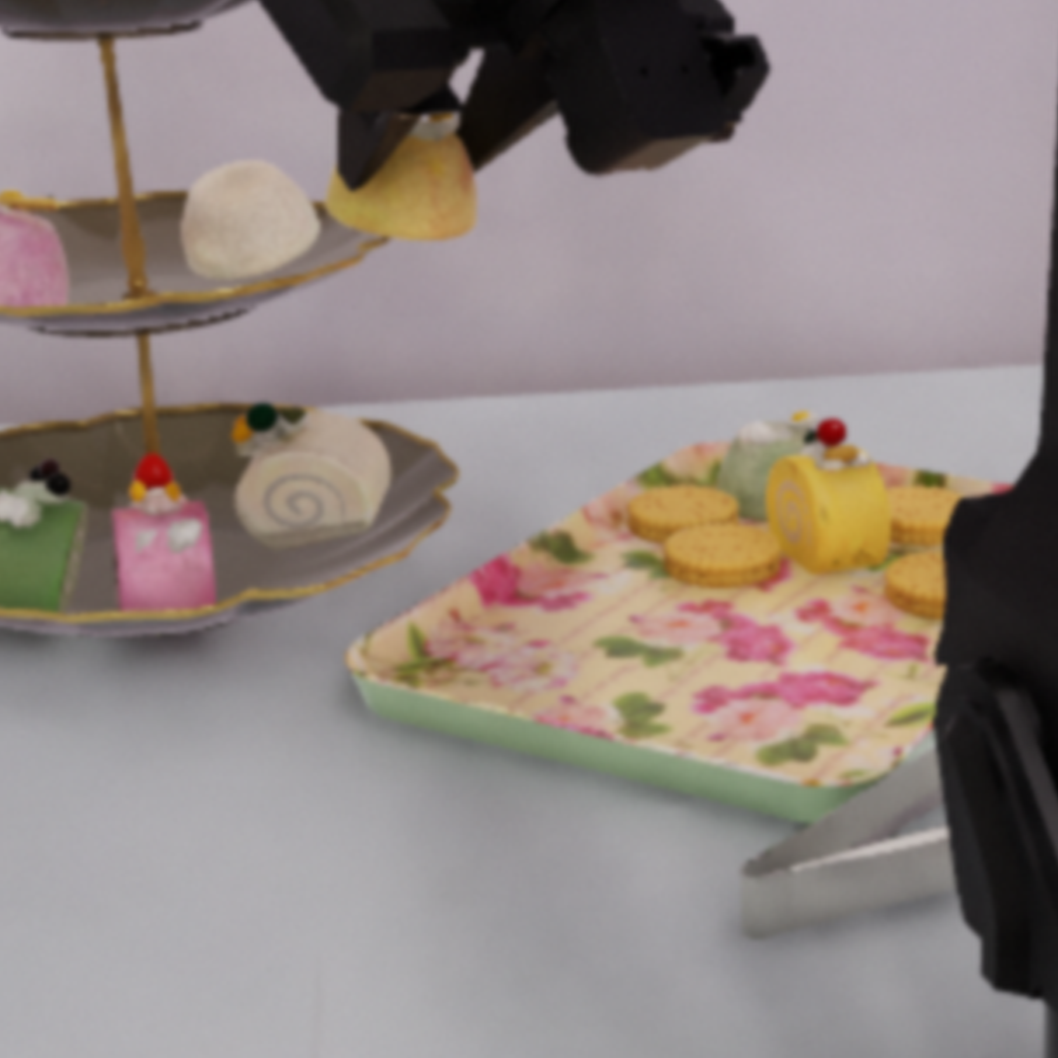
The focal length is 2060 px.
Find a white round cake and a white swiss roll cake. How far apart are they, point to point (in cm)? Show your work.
White round cake: at (234, 231), depth ≈ 84.4 cm
White swiss roll cake: at (339, 461), depth ≈ 85.5 cm
Offset in the image plane ≈ 10.4 cm
Depth offset = 85.5 - 84.4 = 1.1 cm
Straight-line distance = √(offset in the image plane² + depth offset²) = √(10.4² + 1.1²) = 10.5 cm
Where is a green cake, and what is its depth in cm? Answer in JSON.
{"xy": [15, 565], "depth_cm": 77.3}
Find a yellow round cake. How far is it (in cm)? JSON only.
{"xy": [426, 161], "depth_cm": 74.2}
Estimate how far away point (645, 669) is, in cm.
76.1
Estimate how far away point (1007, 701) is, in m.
0.433
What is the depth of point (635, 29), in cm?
67.5
